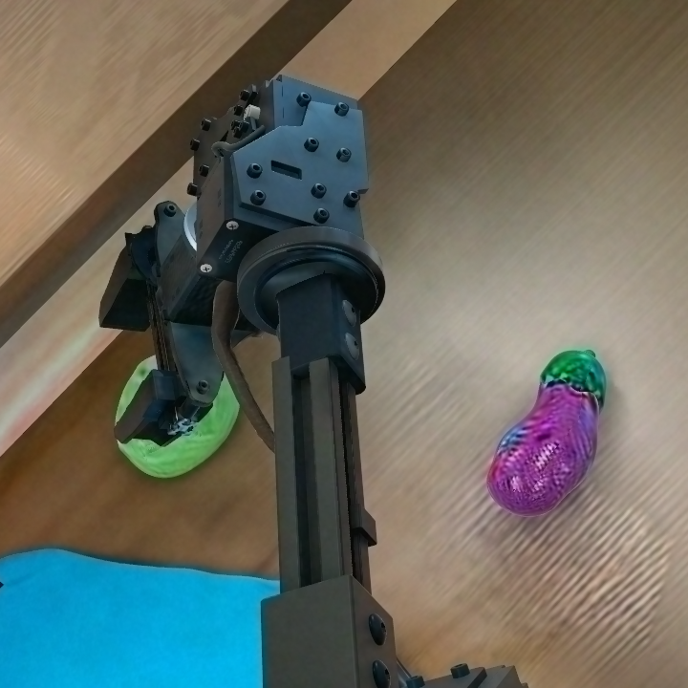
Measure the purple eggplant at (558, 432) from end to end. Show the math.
Physical span ≈ 7.1 cm
Edge pixels: (510, 513), (600, 364)
Apparent span = √((600 − 510)² + (513 − 364)²) = 174 px
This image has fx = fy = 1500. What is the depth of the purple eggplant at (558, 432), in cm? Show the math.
Distance from the camera = focal length × physical span ÷ apparent span = 1500 × 7.1 ÷ 174 = 61.2 cm
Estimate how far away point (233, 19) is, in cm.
61.4
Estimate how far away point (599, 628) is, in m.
0.57
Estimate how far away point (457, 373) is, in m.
0.65
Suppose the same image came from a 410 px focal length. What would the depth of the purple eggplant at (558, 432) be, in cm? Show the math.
Distance from the camera = focal length × physical span ÷ apparent span = 410 × 7.1 ÷ 174 = 16.7 cm
